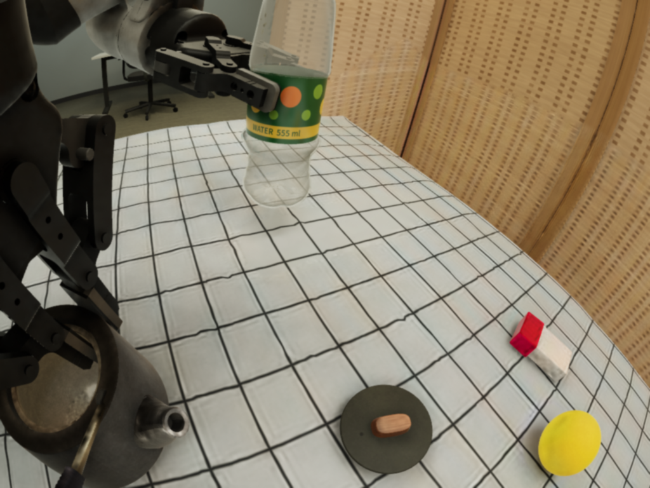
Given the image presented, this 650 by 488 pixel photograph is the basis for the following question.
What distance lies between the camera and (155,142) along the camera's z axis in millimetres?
426

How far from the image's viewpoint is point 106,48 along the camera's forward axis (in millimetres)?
227

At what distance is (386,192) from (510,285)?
0.667 ft

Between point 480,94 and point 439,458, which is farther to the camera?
point 480,94

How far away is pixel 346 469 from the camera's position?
13.9 centimetres

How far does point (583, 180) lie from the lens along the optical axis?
1.401 feet

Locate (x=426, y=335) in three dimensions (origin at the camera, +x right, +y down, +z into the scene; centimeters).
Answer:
(8.4, 7.5, 22.6)

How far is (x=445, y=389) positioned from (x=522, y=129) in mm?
611

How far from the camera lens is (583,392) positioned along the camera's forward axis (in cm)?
18.5

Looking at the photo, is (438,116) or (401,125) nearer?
(438,116)

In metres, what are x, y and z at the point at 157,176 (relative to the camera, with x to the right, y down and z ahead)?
(-0.224, -0.089, 0.345)

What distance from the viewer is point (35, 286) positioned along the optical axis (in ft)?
0.59

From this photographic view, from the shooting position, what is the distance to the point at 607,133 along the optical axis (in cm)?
35.5

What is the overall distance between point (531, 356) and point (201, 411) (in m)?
0.27

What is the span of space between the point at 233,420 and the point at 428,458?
4.93 inches

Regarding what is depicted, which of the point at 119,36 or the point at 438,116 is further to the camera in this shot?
the point at 438,116

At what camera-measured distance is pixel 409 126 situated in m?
0.83
